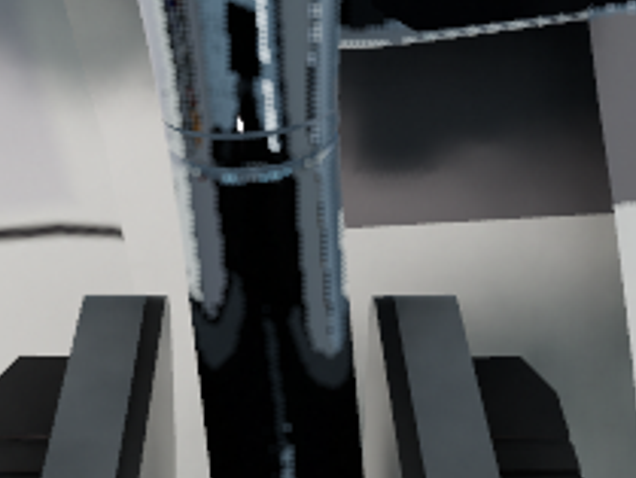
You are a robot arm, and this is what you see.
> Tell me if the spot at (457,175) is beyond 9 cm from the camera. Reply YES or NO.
YES
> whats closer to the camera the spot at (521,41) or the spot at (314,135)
the spot at (314,135)
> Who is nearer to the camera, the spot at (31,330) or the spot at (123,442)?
the spot at (123,442)
